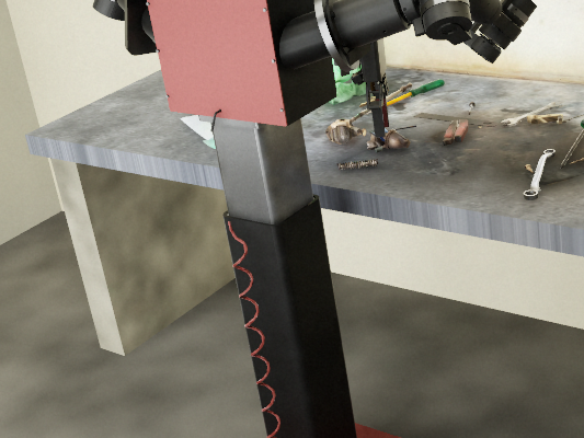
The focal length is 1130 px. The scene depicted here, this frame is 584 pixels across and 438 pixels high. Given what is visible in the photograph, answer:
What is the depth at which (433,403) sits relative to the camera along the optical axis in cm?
300.9

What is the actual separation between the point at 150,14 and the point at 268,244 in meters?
0.525

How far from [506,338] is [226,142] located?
1.292 metres

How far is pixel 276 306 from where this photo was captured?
2.417 m

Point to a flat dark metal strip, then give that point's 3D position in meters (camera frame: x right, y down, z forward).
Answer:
(449, 117), at (0.393, -0.253, 2.820)

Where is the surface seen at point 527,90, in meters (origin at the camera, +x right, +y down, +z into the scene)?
(0.608, -0.332, 2.917)

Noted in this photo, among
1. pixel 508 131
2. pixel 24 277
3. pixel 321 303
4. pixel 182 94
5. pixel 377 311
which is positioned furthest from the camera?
pixel 24 277

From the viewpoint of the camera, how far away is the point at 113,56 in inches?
157.01

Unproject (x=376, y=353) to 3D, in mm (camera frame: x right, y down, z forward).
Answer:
(244, 389, 3275)

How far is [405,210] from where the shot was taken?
8.019 feet

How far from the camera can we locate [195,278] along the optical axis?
3.680 meters

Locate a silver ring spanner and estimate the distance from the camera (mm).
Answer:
(549,153), 2505 mm

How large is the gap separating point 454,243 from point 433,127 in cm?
68.4

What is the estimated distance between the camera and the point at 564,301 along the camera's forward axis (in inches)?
126.77

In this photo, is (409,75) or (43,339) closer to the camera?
(409,75)

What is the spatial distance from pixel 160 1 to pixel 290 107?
34.3 centimetres

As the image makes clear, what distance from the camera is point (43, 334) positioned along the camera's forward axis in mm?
3685

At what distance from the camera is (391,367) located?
10.486ft

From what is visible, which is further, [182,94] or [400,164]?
[400,164]
